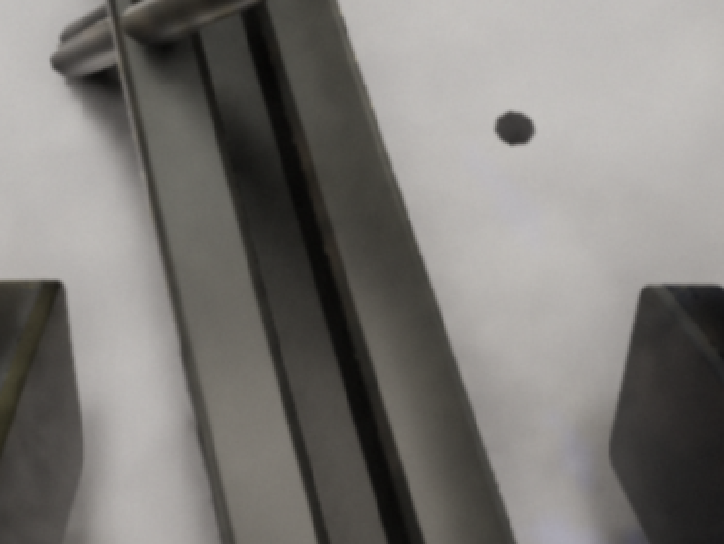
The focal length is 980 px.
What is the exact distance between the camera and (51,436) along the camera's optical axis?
0.08m

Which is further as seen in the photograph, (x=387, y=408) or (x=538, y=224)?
(x=538, y=224)

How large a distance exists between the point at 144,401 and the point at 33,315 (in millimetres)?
32

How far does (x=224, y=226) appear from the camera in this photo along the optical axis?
0.09m

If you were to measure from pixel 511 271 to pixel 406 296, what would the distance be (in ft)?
0.11

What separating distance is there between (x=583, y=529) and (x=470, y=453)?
0.100 feet

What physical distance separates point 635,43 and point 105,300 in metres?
0.08

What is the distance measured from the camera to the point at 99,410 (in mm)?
110

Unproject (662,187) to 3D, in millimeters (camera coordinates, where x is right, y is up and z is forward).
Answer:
(38, 11, 130)

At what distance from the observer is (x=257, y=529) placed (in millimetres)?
82

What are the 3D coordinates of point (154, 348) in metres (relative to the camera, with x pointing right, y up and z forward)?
(-0.025, -0.009, 0.114)

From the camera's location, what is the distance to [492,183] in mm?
128

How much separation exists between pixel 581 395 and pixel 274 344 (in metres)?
0.04

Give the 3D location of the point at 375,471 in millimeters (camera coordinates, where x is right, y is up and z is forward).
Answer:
(1, -19, 92)

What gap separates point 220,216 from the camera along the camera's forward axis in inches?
3.71

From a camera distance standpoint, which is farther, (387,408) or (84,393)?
(84,393)

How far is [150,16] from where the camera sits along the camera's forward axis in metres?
0.10

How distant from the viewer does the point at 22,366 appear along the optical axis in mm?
74

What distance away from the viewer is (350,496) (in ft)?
0.30
